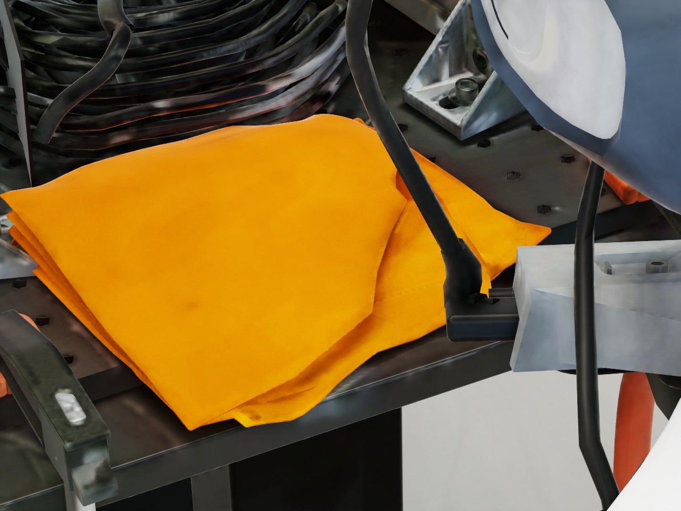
(1) Compare the depth of the clamp located at (23, 367) and the black cable coil located at (299, 22); which is closer to the camera?
Solution: The clamp.
(2) Depth reading at the orange folded cloth located at (241, 249)?
Solution: 962 mm.
(3) Report the depth value at the point at (47, 53).
Solution: 1038 mm.
(4) Work out whether the point at (645, 433) or the point at (670, 7) is the more distant one.
Solution: The point at (645, 433).
